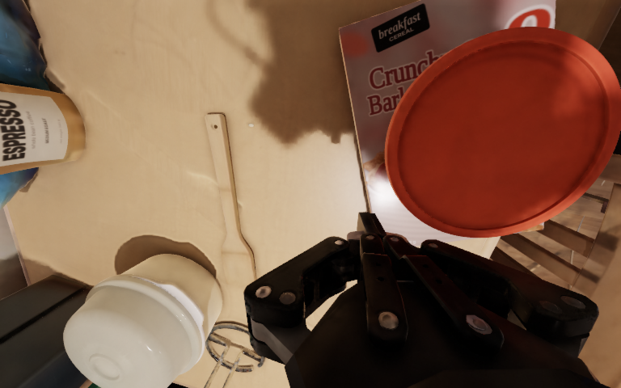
Query: depth from camera for the wooden spatula at (240, 251)
Use inches. Use a full sentence.
Result: The wooden spatula at (240, 251) sits 15.3 inches from the camera.
Query: I wonder if the domed white lid at (154, 335) is further away from the camera than the white lidded container at (205, 305).
Result: No.
Query: Give an estimate of the distance between the domed white lid at (154, 335) and pixel (491, 118). Use inches. Use a full sentence.
Result: distance from the domed white lid at (154, 335) to pixel (491, 118) is roughly 17.7 inches
Query: How far is the metal paper towel holder at (238, 369) beyond pixel (114, 180) as seen from the camera? Use inches. Use a full sentence.
Result: The depth gap between pixel (114, 180) and the farther metal paper towel holder at (238, 369) is 3.8 inches.
Query: Find the depth of the orange round lid at (535, 107). Use inches. Use a full sentence.
Result: The scene depth at the orange round lid at (535, 107) is 6.4 inches.
